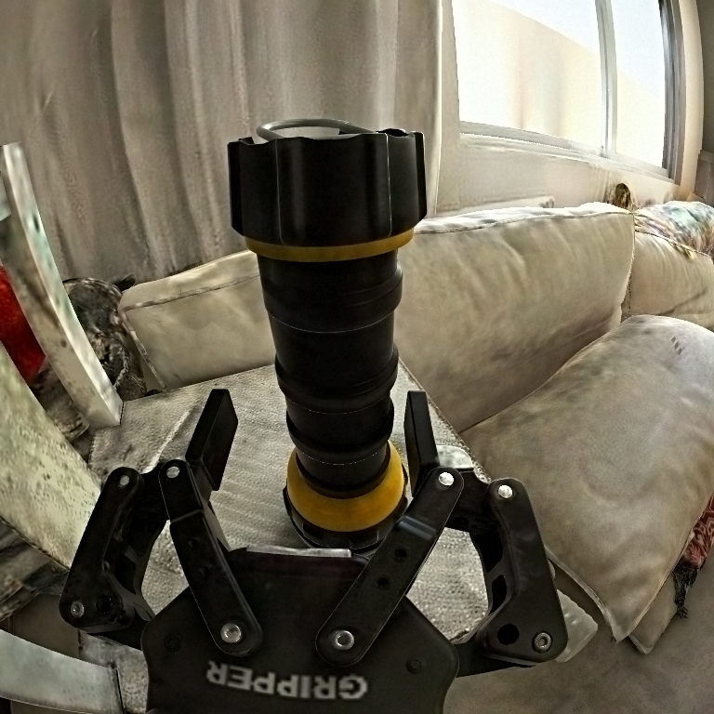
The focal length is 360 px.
Of the two, the spot at pixel (689, 515) and the black yellow torch near (345, 312), which one is farther back?
=> the spot at pixel (689, 515)
How much is the distance from the spot at pixel (558, 357) to the black yellow torch near (345, 312)?
=> 24.3 in
Work out how far the spot at pixel (558, 357) is from the camera's viewpoint.
=> 23.1 in
Quick one: depth of the spot at pixel (395, 479)?
=> 6.4 in
Distance of the spot at pixel (282, 641) from the lens?
=> 2.6 in
how far away is the spot at pixel (378, 520) from the camera in this shot
=> 6.2 in
For this image, is the spot at pixel (11, 356) less than 6 in away from the camera? True or false?
=> false
